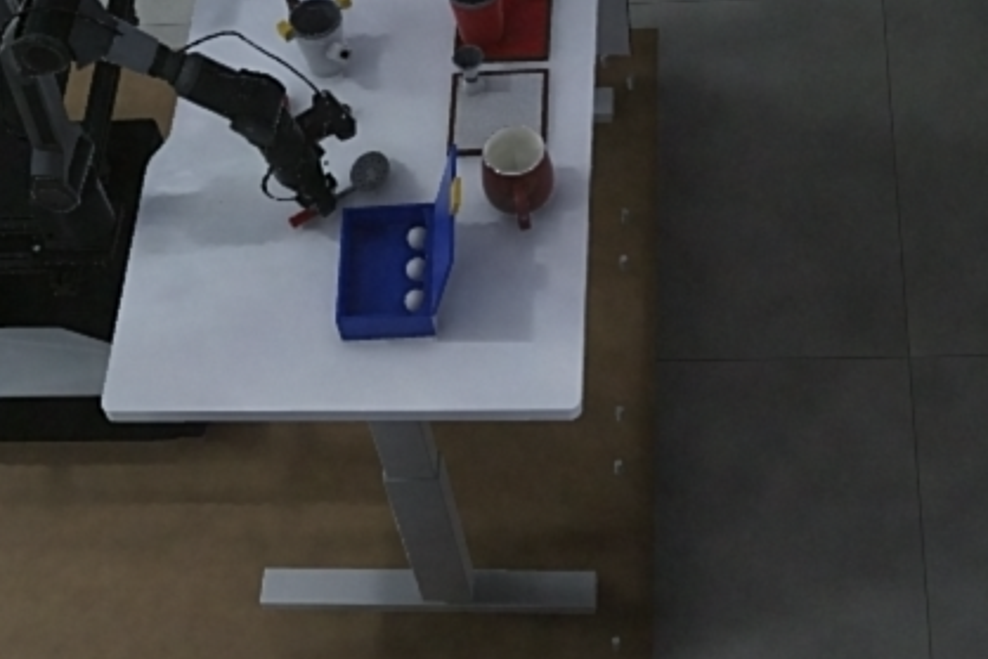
[request] Estimate the actual length of the dark red mug at (525, 192).
[reply] ~0.13 m
[request] To pick up the dark red mug at (525, 192), how wide is it across?
[reply] ~0.09 m
[request] I'd like the distance from the camera to the ice chest.
[reply] ~2.38 m
[request] I'd like the distance from the camera to the red tin at (476, 8).
[reply] ~2.44 m
